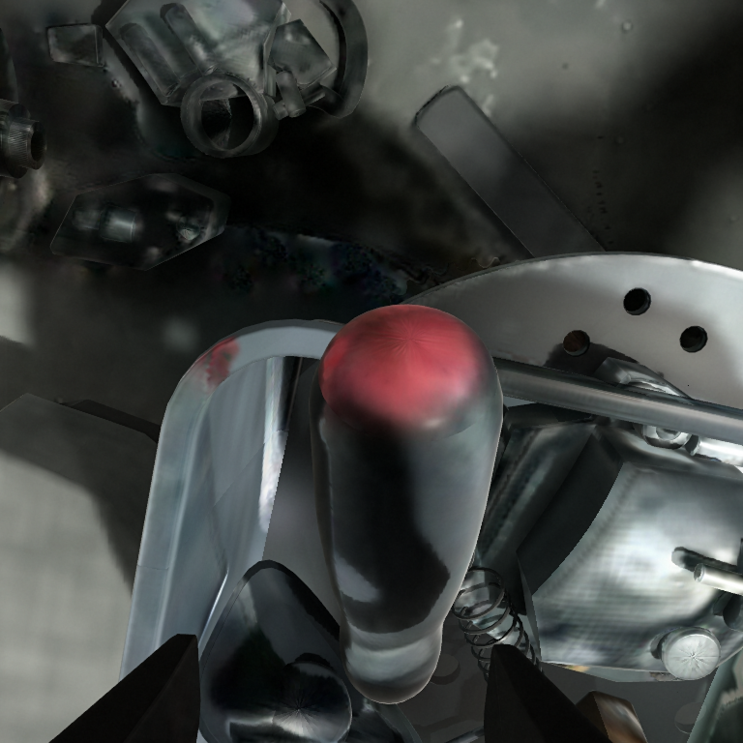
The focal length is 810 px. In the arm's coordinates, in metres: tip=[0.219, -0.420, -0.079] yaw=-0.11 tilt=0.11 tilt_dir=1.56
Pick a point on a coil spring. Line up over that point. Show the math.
Coil spring: pixel (501, 618)
Where the gripper would land: (347, 599)
Error right in the picture ~ 0.035 m
Error up in the picture ~ -0.032 m
Picture right, in the arm's axes = (cos(yaw), sin(yaw)) = (cos(-0.11), sin(-0.11)) = (0.994, -0.110)
Picture up, in the arm's axes = (-sin(yaw), cos(yaw)) = (0.110, 0.994)
Move = error right * picture right + error up * picture up = 0.035 * (0.994, -0.110) + (-0.032) * (0.110, 0.994) = (0.031, -0.036) m
Target = tip + move = (0.219, -0.420) + (0.031, -0.036) = (0.250, -0.456) m
Length of the move = sqrt(0.031**2 + (-0.036)**2) = 0.048 m
Lined up already (within 0.02 m)? 0.048 >= 0.02, so no
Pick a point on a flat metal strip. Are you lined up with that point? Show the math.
Flat metal strip: pixel (507, 182)
Where the gripper would land: (347, 599)
Error right in the picture ~ 0.072 m
Error up in the picture ~ 0.051 m
Picture right, in the arm's axes = (cos(yaw), sin(yaw)) = (cos(-0.11), sin(-0.11)) = (0.994, -0.110)
Picture up, in the arm's axes = (-sin(yaw), cos(yaw)) = (0.110, 0.994)
Move = error right * picture right + error up * picture up = 0.072 * (0.994, -0.110) + 0.051 * (0.110, 0.994) = (0.077, 0.043) m
Target = tip + move = (0.219, -0.420) + (0.077, 0.043) = (0.296, -0.377) m
Length of the move = sqrt(0.077**2 + 0.043**2) = 0.088 m
Lined up (within 0.02 m)? 0.088 >= 0.02, so no
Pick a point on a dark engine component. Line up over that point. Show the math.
Dark engine component: pixel (148, 238)
Where the gripper would land: (347, 599)
Error right in the picture ~ -0.102 m
Error up in the picture ~ 0.021 m
Picture right, in the arm's axes = (cos(yaw), sin(yaw)) = (cos(-0.11), sin(-0.11)) = (0.994, -0.110)
Picture up, in the arm's axes = (-sin(yaw), cos(yaw)) = (0.110, 0.994)
Move = error right * picture right + error up * picture up = -0.102 * (0.994, -0.110) + 0.021 * (0.110, 0.994) = (-0.099, 0.032) m
Target = tip + move = (0.219, -0.420) + (-0.099, 0.032) = (0.120, -0.388) m
Length of the move = sqrt((-0.099)**2 + 0.032**2) = 0.104 m
Lined up already (within 0.02 m)? 0.104 >= 0.02, so no
